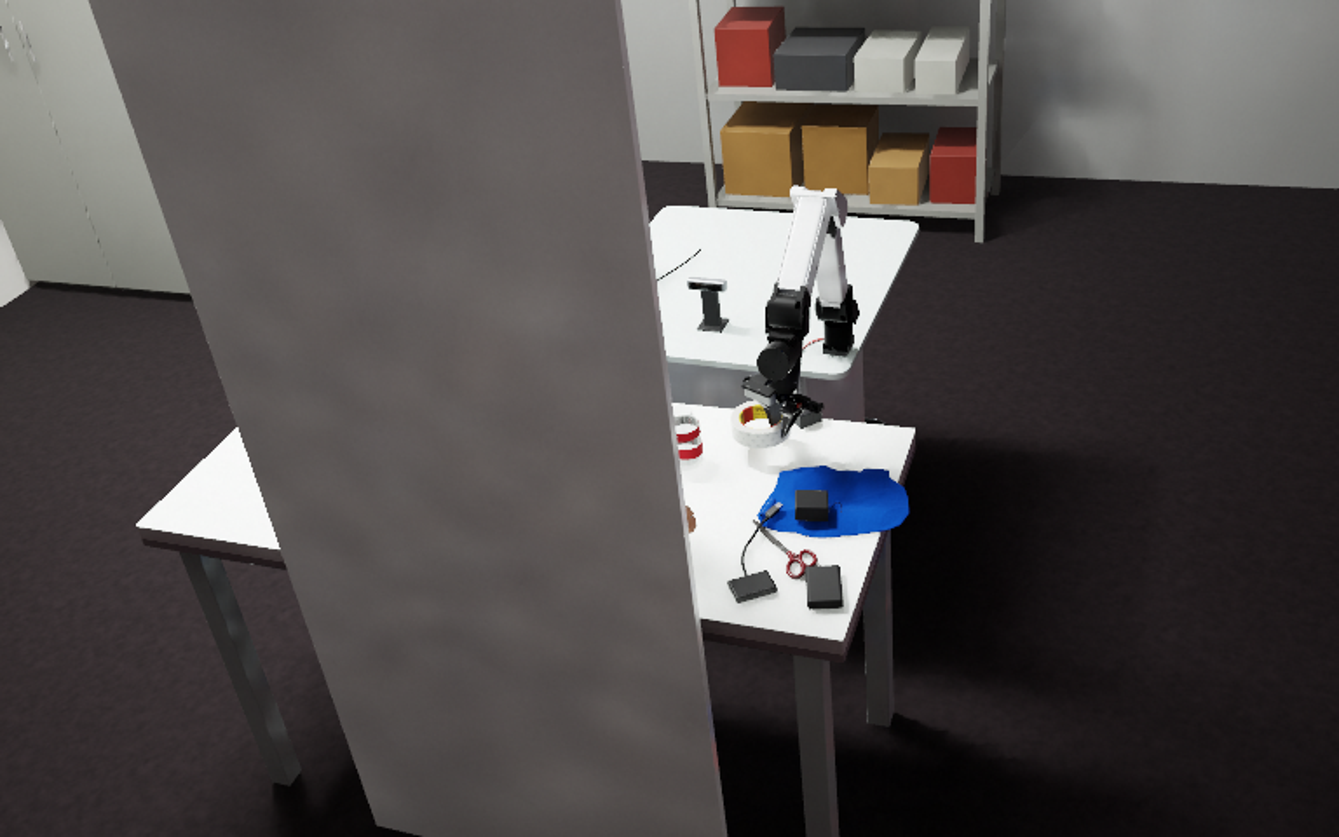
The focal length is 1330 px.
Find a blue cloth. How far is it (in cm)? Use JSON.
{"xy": [867, 508], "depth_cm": 235.3}
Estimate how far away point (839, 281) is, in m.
2.627
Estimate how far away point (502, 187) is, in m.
1.810
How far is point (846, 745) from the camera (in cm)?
289.6
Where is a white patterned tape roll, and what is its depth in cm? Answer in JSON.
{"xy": [750, 407], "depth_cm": 254.6}
